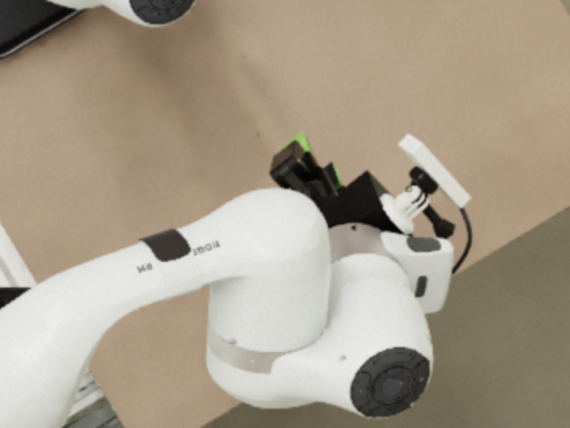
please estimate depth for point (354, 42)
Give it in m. about 2.70 m
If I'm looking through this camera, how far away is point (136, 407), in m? about 2.66 m
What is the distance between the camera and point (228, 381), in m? about 2.16 m
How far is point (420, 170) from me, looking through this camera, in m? about 2.28 m
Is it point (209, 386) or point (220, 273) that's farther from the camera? point (209, 386)
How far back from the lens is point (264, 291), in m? about 2.10 m
